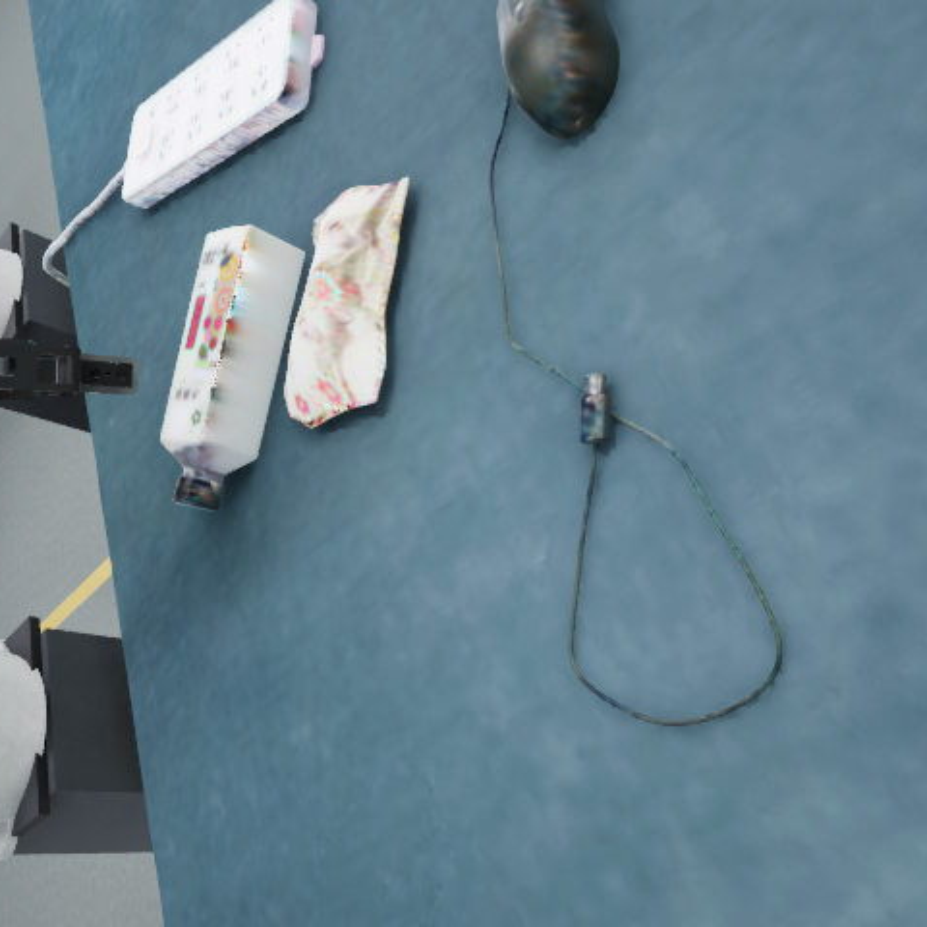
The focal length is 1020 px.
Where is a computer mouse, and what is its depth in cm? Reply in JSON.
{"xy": [568, 85], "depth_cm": 52.4}
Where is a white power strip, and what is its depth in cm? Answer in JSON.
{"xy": [182, 128], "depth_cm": 83.4}
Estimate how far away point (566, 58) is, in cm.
52.2
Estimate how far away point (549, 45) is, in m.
0.525
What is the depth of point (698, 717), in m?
0.411
